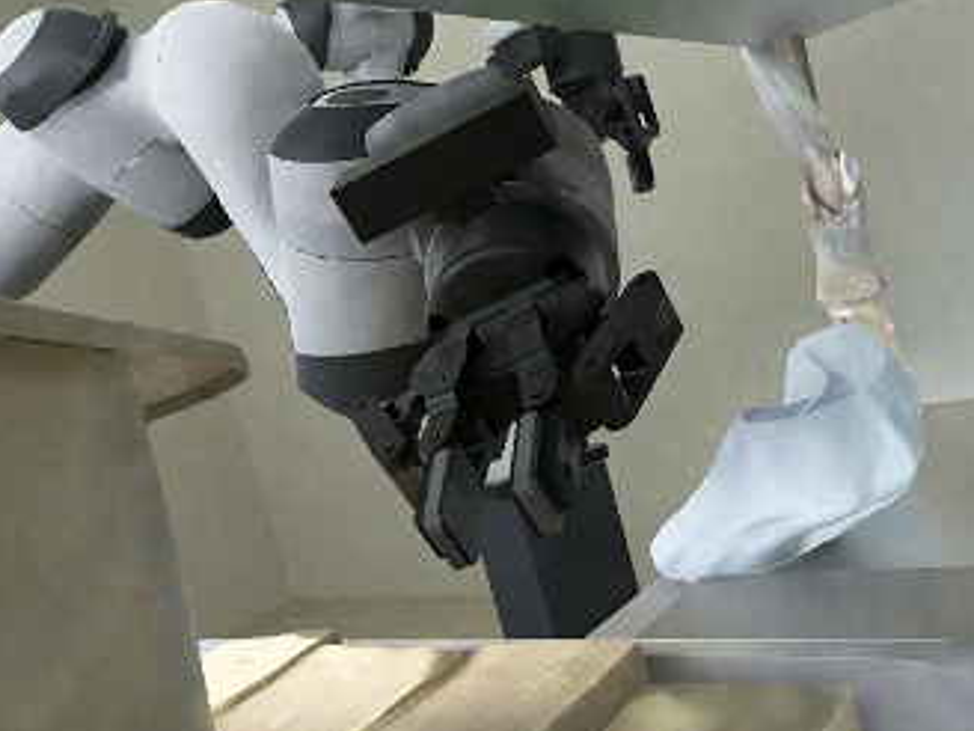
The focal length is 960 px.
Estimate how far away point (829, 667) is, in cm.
30.0
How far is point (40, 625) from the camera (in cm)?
14.6
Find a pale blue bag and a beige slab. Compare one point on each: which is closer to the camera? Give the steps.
Pale blue bag: at (838, 465), depth ≈ 64.2 cm
Beige slab: at (316, 702), depth ≈ 34.3 cm
Comparison: 34.3 < 64.2
Closer to the camera: beige slab
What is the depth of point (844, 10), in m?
0.940
